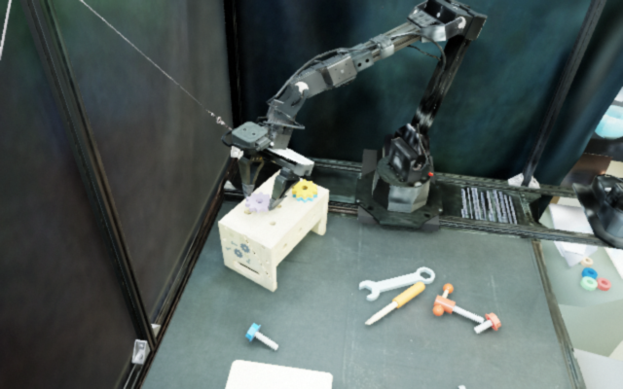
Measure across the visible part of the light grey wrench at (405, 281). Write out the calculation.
Physical size ≈ 14.5 cm
Endpoints: (369, 290), (435, 274)
Size in the image = √((435 - 369)² + (290 - 274)²) = 68 px
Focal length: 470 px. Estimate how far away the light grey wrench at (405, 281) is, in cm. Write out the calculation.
Depth = focal length × physical size / size in the image = 470 × 14.5 / 68 = 100.2 cm
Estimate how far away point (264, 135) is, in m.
0.77
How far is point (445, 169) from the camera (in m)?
1.29
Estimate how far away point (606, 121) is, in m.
1.38
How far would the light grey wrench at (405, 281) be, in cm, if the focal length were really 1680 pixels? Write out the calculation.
Depth = focal length × physical size / size in the image = 1680 × 14.5 / 68 = 358.2 cm
